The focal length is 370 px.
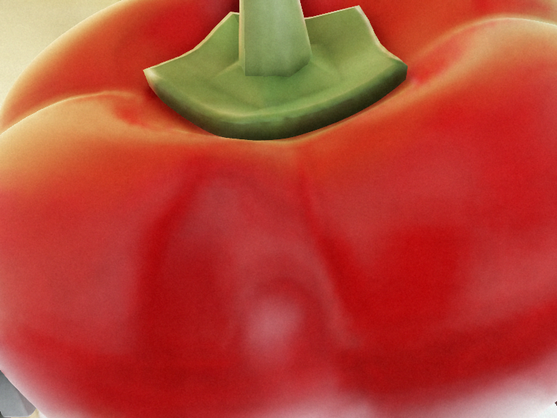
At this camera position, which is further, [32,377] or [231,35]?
[231,35]

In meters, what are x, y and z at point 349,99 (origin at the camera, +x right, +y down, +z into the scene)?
(0.006, -0.010, 0.033)

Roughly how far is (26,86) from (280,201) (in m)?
0.036

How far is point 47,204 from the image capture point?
0.022 meters

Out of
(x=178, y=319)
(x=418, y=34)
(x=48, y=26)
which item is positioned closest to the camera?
(x=178, y=319)

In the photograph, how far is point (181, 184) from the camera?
21 mm

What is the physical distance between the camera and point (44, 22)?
0.444 ft

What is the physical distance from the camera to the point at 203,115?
0.111ft

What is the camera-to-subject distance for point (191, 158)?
23mm

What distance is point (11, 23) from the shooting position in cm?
13.3

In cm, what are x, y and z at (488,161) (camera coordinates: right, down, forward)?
(1.1, -0.3, 2.0)

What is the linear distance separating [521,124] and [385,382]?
0.054ft

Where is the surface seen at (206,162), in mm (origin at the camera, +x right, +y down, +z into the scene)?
(-4, -3, 23)

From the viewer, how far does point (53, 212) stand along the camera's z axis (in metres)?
0.022

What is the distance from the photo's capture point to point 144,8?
0.047m

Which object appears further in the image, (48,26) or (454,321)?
(48,26)

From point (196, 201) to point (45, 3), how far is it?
6.09 inches

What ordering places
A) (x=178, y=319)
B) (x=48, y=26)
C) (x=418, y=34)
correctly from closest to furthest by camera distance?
(x=178, y=319) → (x=418, y=34) → (x=48, y=26)

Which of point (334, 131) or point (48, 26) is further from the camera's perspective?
point (48, 26)

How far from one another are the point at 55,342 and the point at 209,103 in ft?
0.080

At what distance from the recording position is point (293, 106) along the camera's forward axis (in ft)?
0.111
